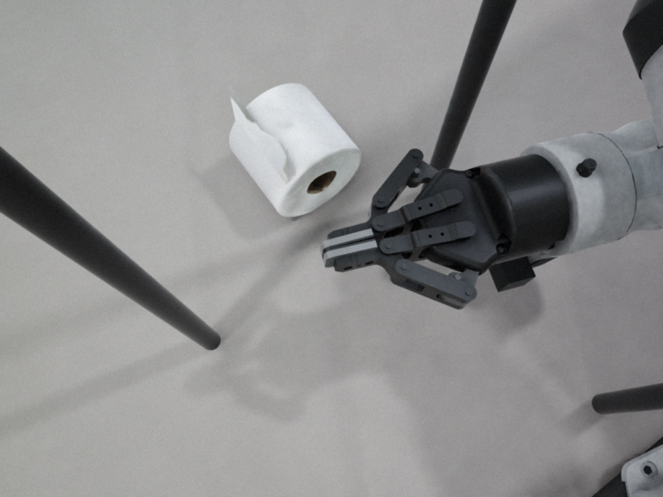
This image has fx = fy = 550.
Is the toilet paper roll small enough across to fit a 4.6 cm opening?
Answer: no
